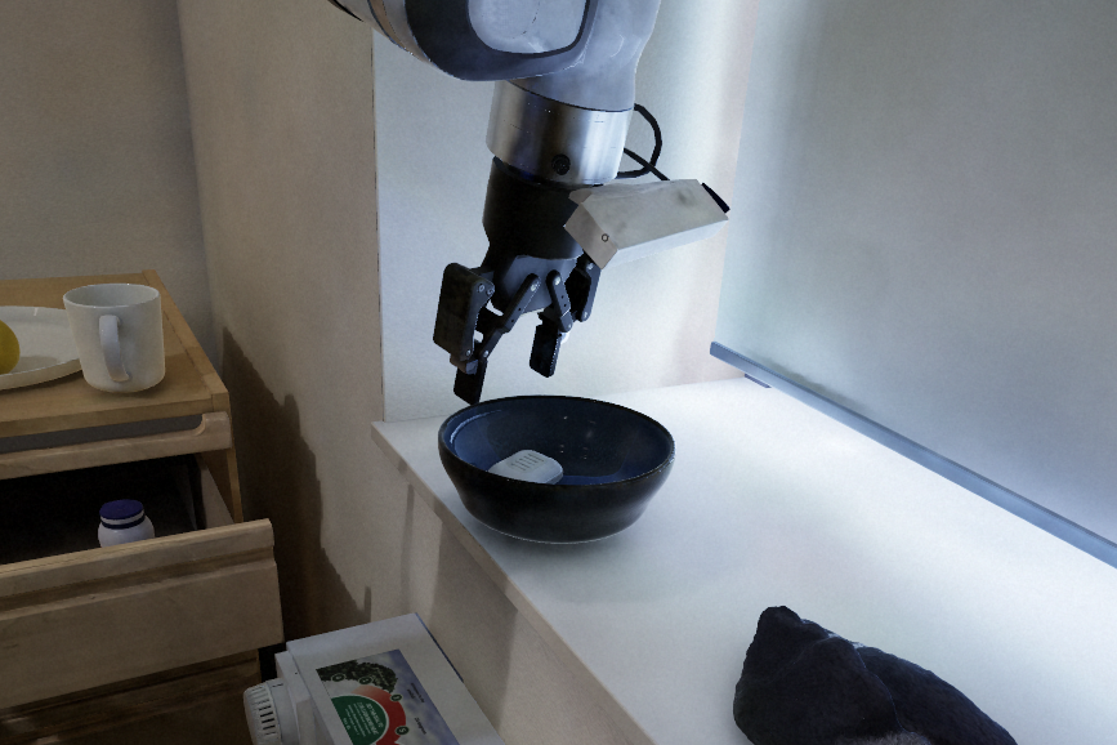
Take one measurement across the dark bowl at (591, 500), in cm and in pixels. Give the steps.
Physical size: about 16.6 cm
Opposite edges: (444, 469), (672, 469)
Size in the image = 672 - 444 = 228 px
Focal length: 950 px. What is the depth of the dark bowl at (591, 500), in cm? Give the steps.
Depth = focal length * physical size / size in the image = 950 * 16.6 / 228 = 69.2 cm
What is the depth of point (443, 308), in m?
0.63
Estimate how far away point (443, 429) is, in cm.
72.9
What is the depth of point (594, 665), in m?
0.59
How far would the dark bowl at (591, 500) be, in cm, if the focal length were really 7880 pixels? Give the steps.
Depth = focal length * physical size / size in the image = 7880 * 16.6 / 228 = 573.7 cm
